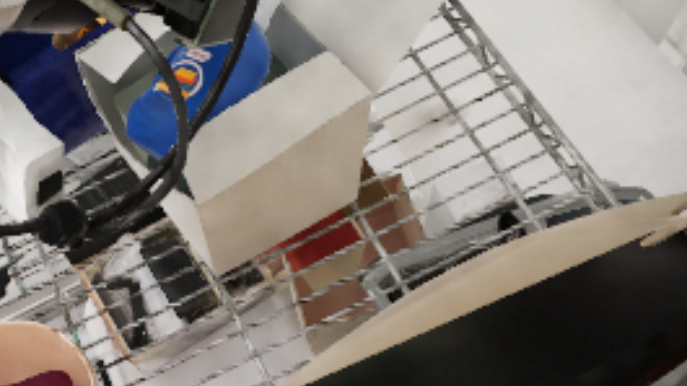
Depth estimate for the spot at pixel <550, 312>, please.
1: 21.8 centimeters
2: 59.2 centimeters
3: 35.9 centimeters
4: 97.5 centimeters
3
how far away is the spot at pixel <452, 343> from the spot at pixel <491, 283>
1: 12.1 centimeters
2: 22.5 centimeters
1
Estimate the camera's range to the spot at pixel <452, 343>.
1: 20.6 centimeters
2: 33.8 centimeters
2
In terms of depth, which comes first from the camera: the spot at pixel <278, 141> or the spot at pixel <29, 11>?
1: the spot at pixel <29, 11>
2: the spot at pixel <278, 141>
1
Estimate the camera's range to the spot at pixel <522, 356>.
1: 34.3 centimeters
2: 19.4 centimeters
1
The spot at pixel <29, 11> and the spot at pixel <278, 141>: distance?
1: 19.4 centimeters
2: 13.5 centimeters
1
